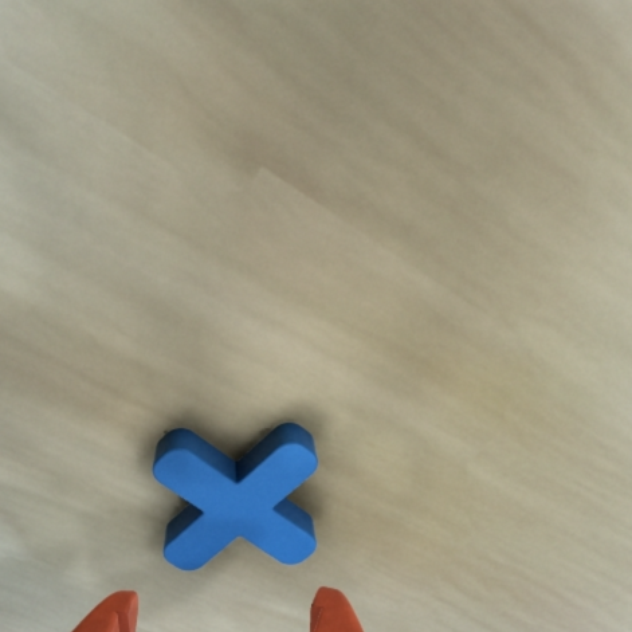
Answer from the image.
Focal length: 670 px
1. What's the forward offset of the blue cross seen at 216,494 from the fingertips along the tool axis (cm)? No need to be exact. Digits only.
2
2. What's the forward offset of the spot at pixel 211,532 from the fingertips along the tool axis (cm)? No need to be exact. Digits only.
2
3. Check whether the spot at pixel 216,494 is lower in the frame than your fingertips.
no
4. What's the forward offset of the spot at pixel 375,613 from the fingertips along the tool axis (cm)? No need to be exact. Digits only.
4
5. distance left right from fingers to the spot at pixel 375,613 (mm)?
right 42
